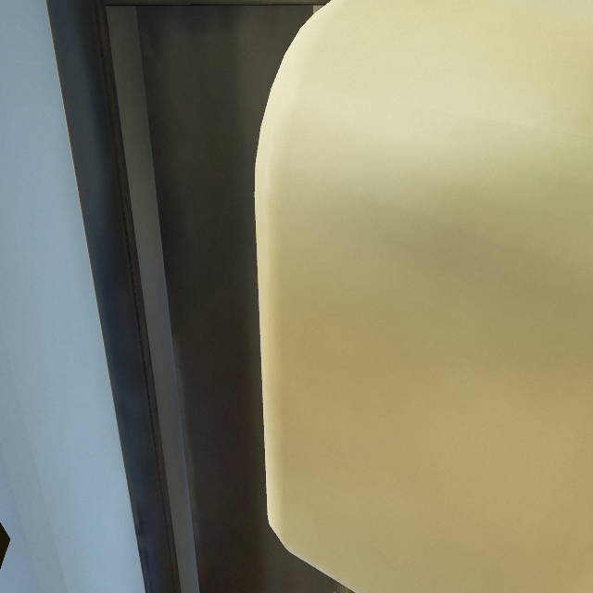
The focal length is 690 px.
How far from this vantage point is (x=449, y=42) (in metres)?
0.09

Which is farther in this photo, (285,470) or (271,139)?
(285,470)

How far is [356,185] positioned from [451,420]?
1.59 inches

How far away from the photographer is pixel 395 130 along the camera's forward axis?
0.287 feet

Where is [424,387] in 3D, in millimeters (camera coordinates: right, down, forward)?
(20, 14, 105)

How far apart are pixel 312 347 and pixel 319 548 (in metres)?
0.06

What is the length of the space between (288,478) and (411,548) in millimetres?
28

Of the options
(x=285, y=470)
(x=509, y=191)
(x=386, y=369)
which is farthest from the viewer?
(x=285, y=470)

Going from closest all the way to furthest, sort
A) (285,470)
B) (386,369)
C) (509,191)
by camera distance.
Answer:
(509,191)
(386,369)
(285,470)

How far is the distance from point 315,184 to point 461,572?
0.08 metres

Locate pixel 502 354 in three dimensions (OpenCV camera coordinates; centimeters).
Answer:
(2.8, 0.8, 9.3)

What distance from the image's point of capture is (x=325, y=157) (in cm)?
9.3

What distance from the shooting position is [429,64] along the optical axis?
87 millimetres

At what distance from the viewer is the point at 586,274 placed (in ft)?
0.26

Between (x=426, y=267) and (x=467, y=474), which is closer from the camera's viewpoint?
(x=426, y=267)

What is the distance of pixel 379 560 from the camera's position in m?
0.14

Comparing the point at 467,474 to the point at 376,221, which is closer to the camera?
the point at 376,221

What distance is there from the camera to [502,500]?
0.365 feet

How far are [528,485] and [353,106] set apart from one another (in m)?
0.06

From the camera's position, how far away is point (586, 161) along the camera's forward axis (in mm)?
78

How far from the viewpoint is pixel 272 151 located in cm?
9.8

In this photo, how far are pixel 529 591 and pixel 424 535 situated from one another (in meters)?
0.02

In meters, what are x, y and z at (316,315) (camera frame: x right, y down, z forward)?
(0.003, 0.003, 0.109)
